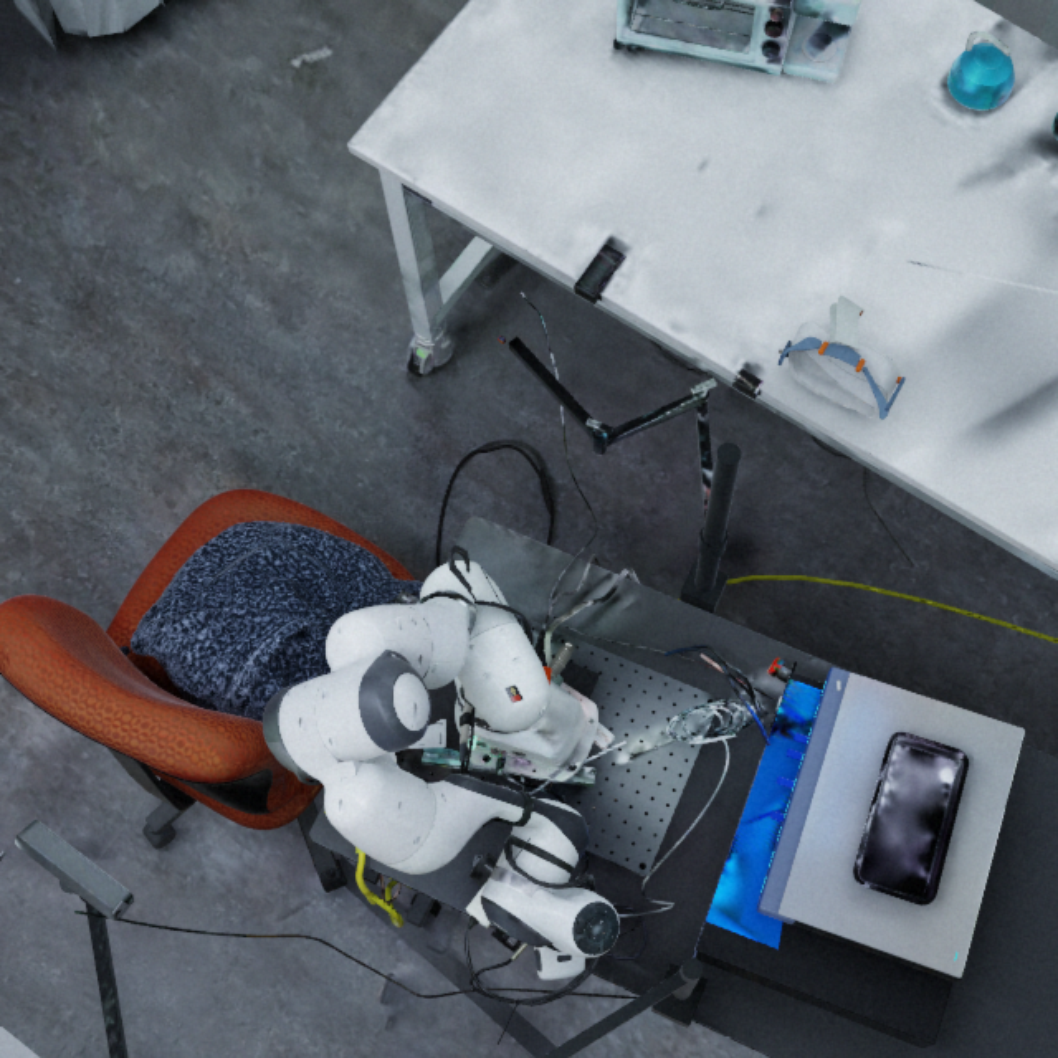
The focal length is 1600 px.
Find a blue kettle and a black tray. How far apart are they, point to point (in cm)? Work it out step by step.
Blue kettle: at (981, 66), depth ~ 282.4 cm
Black tray: at (911, 794), depth ~ 233.2 cm
Offset across the image ~ 122.8 cm
Depth offset = 282.4 - 233.2 = 49.2 cm
Straight-line distance = sqrt(offset across the image**2 + depth offset**2) = sqrt(122.8**2 + 49.2**2) = 132.3 cm
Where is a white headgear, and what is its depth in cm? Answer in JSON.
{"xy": [847, 379], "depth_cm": 259.5}
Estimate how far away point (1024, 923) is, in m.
2.386
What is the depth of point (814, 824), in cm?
232.3
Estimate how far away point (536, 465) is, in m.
3.510
